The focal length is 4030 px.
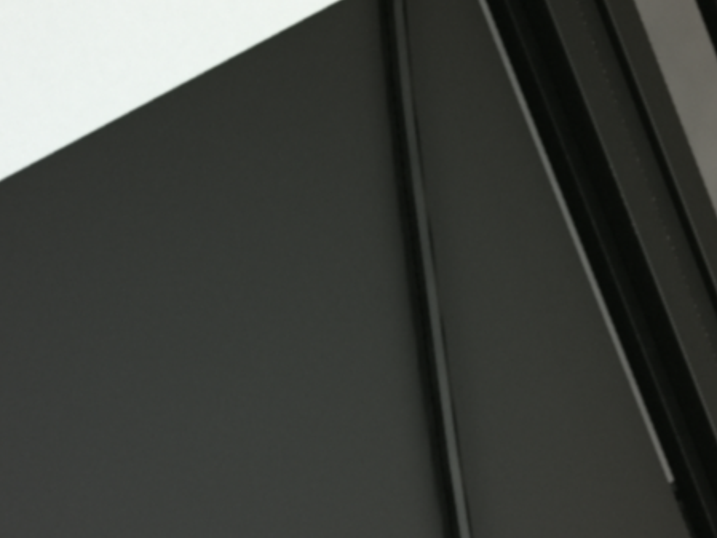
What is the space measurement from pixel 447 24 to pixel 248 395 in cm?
12.8

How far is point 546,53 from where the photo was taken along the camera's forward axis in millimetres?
1184

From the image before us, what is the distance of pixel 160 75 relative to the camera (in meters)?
1.10

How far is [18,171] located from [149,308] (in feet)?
0.18

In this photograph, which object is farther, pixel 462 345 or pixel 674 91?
pixel 674 91

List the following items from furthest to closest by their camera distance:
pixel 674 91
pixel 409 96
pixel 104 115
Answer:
1. pixel 674 91
2. pixel 409 96
3. pixel 104 115

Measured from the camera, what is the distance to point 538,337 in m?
1.20

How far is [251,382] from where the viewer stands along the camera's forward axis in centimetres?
114.3

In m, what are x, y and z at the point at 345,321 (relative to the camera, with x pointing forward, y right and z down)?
(1.161, -0.004, 0.015)

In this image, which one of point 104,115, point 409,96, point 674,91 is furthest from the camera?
point 674,91

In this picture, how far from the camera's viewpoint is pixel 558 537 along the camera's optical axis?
119.8 centimetres

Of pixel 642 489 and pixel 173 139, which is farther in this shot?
pixel 642 489

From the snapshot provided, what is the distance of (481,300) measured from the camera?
1186 millimetres

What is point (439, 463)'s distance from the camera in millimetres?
1177

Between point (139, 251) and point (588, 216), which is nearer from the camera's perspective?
point (139, 251)

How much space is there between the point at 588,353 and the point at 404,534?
8.4 centimetres

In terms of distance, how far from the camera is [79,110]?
1.09m

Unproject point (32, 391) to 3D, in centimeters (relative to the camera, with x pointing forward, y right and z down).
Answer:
(110.5, -8.9, 3.4)

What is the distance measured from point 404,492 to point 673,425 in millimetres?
96

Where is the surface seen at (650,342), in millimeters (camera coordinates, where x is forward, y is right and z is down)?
(1214, 88, 22)

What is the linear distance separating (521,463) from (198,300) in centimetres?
12.0

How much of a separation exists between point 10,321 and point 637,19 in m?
0.22

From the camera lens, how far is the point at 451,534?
117.5 centimetres
